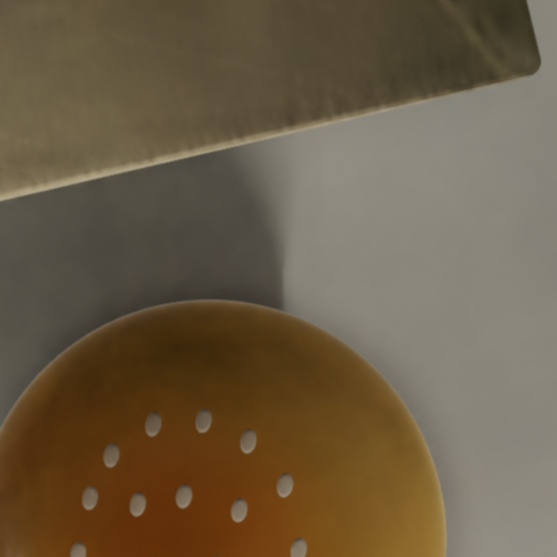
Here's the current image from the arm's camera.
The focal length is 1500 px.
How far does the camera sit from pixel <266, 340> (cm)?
~22.8 cm
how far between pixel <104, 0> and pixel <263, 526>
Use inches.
~4.0 in
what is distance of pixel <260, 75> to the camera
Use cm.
~13.9 cm
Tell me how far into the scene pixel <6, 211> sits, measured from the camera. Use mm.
~270 mm
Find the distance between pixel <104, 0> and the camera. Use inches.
~5.5 in
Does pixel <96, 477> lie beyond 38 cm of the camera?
No
